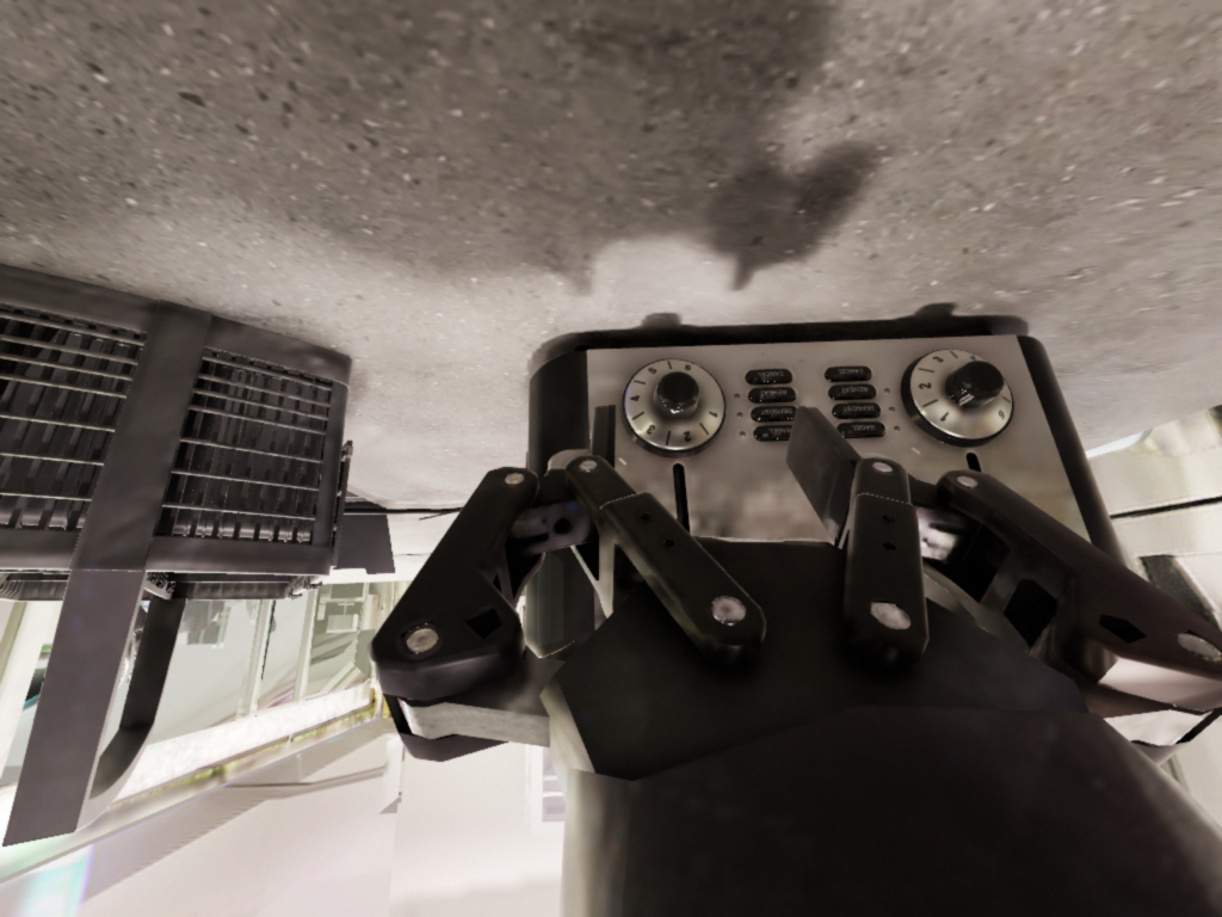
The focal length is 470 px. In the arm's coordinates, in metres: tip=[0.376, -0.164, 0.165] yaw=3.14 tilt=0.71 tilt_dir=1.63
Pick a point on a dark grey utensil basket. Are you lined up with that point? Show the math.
Dark grey utensil basket: at (152, 392)
Where the gripper would land if lowered straight down: (680, 245)
Error right in the image ~ -0.226 m
Error up in the image ~ -0.024 m
Image right, in the arm's axes = (cos(yaw), sin(yaw)) = (cos(3.14), sin(3.14)) = (-1.000, 0.002)
Image up, in the arm's axes = (-sin(yaw), cos(yaw)) = (-0.002, -1.000)
Move = error right * image right + error up * image up = -0.226 * (-1.000, 0.002) + (-0.024) * (-0.002, -1.000) = (0.226, 0.024) m
Target = tip + move = (0.376, -0.164) + (0.226, 0.024) = (0.602, -0.140) m
Distance to move = sqrt(0.226**2 + 0.024**2) = 0.227 m
Lined up (within 0.02 m)? 0.227 >= 0.02, so no
